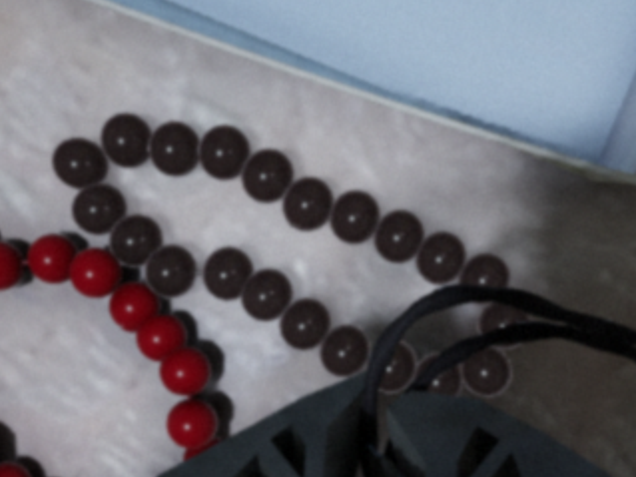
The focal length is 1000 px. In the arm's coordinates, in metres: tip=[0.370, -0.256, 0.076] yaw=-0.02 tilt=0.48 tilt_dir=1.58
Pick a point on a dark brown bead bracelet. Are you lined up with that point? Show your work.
Dark brown bead bracelet: pixel (316, 206)
Spot straight below the gripper: (398, 385)
Gap right in the image ~ -0.015 m
Gap up in the image ~ 0.034 m
Image right, in the arm's axes = (cos(yaw), sin(yaw)) = (cos(-0.02), sin(-0.02)) = (1.000, -0.020)
Image up, in the arm's axes = (-sin(yaw), cos(yaw)) = (0.020, 1.000)
Move = gap right * image right + gap up * image up = -0.015 * (1.000, -0.020) + 0.034 * (0.020, 1.000) = (-0.014, 0.034) m
Goal = tip + move = (0.370, -0.256) + (-0.014, 0.034) = (0.356, -0.222) m
Length of the move = sqrt((-0.014)**2 + 0.034**2) = 0.037 m
Lined up (within 0.02 m)? 0.037 >= 0.02, so no
